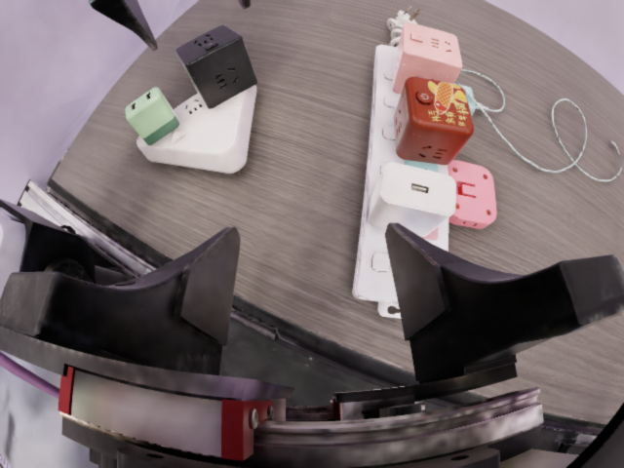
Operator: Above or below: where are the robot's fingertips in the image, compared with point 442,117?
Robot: The robot's fingertips appear below point 442,117 in the image.
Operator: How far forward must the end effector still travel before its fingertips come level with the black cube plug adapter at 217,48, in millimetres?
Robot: The black cube plug adapter at 217,48 is 177 mm ahead.
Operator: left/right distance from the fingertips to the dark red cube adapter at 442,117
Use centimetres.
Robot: It's 10.5 cm right.
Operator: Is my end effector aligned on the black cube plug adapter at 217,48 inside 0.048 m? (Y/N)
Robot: N
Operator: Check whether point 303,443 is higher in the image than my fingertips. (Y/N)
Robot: N.
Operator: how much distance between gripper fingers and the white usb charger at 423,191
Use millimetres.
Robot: About 93 mm from the white usb charger at 423,191.
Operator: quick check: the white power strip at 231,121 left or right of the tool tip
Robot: It's left for the white power strip at 231,121.
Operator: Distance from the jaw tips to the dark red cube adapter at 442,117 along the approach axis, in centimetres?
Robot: Around 9.9 cm forward.
